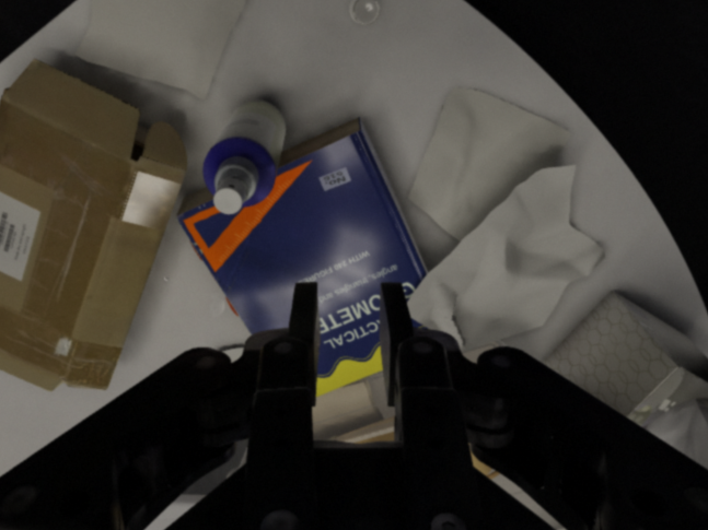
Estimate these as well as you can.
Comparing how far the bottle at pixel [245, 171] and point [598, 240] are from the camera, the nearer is the bottle at pixel [245, 171].
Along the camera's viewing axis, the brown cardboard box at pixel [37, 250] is 49.3 cm out.
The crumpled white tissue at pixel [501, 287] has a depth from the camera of 57.8 cm.
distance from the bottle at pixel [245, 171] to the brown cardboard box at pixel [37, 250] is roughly 24.9 cm
